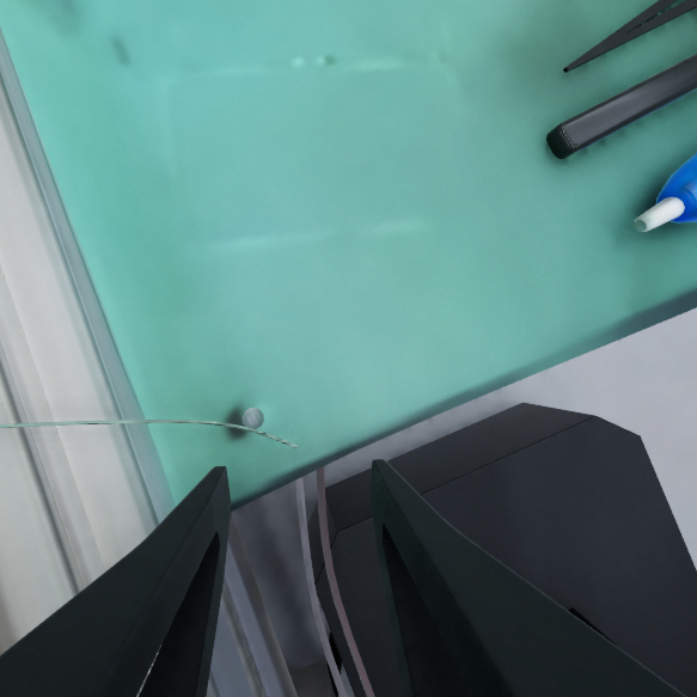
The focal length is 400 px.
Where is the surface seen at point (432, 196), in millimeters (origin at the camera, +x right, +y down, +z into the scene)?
(31, -58, 149)

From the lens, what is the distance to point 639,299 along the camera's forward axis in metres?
0.16

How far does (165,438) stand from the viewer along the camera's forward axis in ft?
0.43

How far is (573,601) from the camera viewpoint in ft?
2.32

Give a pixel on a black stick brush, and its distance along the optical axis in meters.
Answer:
[690,69], 0.159 meters

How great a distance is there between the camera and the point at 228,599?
14.7 cm

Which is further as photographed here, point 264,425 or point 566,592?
point 566,592

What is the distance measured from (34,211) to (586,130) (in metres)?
0.19

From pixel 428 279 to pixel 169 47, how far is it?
0.418 ft

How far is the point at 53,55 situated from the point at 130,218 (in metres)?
0.06

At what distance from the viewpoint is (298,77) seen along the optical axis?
14.1cm

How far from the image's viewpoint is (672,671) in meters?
0.73

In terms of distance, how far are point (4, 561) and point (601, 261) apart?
0.22 m

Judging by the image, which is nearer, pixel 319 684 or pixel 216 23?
pixel 216 23

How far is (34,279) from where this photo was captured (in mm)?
106

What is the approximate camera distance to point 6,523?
105mm

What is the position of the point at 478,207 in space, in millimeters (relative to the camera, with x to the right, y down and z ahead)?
(49, -55, 152)

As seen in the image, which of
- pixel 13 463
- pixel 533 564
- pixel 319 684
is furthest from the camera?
pixel 319 684
